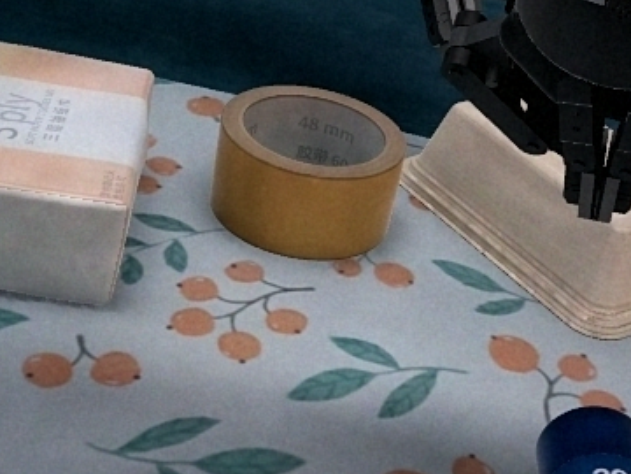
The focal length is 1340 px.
[INFO] point (x=270, y=57) ↔ the yellow tape roll located at (x=298, y=141) distance: 157 mm
[INFO] the tissue box located at (x=77, y=160) depth (from camera): 620 mm
[INFO] closer to camera (the yellow tape roll located at (x=298, y=141) vs point (x=226, y=318)): Point (x=226, y=318)
